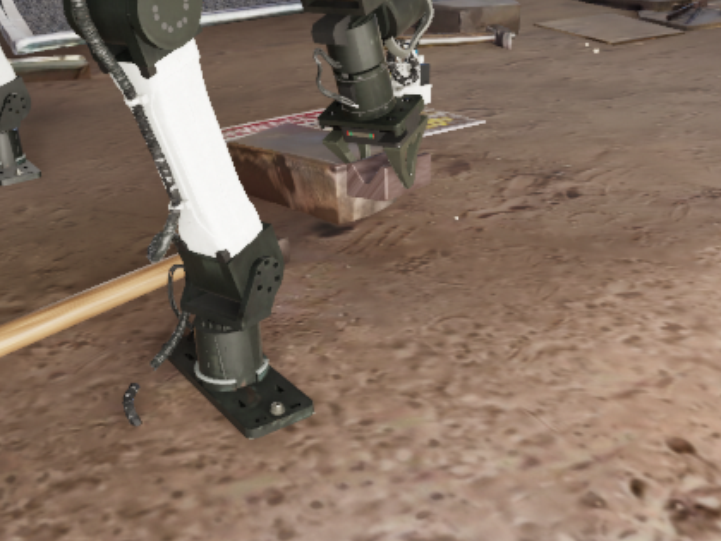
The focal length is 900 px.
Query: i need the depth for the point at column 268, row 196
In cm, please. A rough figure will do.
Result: 131 centimeters
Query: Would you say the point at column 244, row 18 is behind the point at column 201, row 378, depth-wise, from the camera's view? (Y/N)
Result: Y
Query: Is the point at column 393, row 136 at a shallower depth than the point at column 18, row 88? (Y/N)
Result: Y
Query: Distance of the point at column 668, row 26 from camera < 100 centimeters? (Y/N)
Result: N
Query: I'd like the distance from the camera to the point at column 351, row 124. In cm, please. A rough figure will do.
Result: 95 centimeters
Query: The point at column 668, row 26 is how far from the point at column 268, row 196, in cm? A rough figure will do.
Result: 172 centimeters
